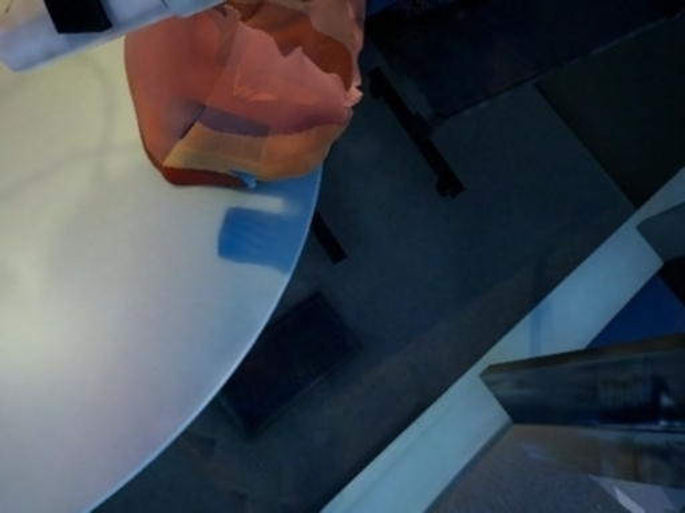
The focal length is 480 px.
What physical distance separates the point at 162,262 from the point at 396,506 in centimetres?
126.8

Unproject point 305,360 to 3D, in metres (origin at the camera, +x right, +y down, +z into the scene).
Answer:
(-0.113, 0.318, 1.484)

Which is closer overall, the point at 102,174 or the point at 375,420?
the point at 102,174

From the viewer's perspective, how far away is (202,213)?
0.451m

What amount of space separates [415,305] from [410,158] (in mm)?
560

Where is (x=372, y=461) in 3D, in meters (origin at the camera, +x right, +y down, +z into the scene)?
(0.089, 0.610, 1.438)

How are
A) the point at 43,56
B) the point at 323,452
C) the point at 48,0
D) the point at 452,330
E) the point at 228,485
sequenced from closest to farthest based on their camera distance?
the point at 48,0, the point at 43,56, the point at 228,485, the point at 323,452, the point at 452,330

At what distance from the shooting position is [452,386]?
1574 millimetres

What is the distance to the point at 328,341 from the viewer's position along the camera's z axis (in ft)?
4.988

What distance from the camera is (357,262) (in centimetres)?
162.9

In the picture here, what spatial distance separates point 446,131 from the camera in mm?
1893

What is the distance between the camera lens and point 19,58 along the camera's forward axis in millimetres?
210

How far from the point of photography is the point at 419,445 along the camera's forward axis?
4.882 ft

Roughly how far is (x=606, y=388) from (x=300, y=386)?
81.7cm

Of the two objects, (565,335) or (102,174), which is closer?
(102,174)

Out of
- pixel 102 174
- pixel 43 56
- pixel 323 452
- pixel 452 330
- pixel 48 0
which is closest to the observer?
pixel 48 0

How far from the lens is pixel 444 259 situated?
5.642ft

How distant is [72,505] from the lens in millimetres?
361

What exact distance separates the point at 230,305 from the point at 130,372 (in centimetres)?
9.7

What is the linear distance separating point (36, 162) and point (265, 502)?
3.918 ft

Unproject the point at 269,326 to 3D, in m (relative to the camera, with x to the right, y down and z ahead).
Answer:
(-0.224, 0.215, 1.486)

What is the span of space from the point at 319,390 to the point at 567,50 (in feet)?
3.623

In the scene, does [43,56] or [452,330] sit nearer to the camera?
[43,56]
